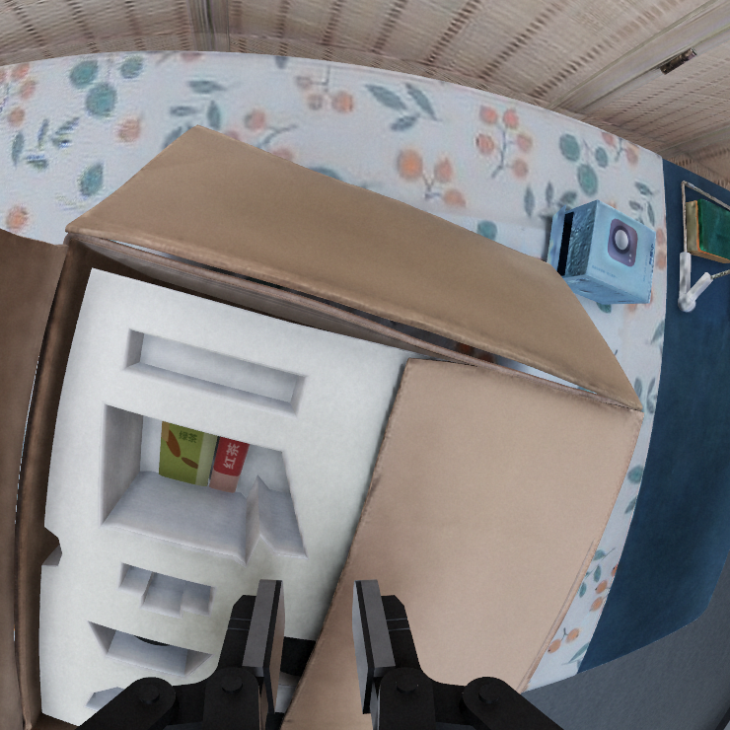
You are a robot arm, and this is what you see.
Query: Need the closer of the red tea sachet at x=222, y=474 and the small blue box at x=594, y=230 to the camera.
(1) the red tea sachet
(2) the small blue box
Result: 1
Query: Need the closer of the metal wire stand at x=684, y=297 and the surface at x=208, y=654 to the camera.
(1) the metal wire stand at x=684, y=297
(2) the surface at x=208, y=654
Result: 2
Query: Need the closer of the surface at x=13, y=347 and the surface at x=679, y=364 to the camera.
(1) the surface at x=13, y=347
(2) the surface at x=679, y=364
Result: 1
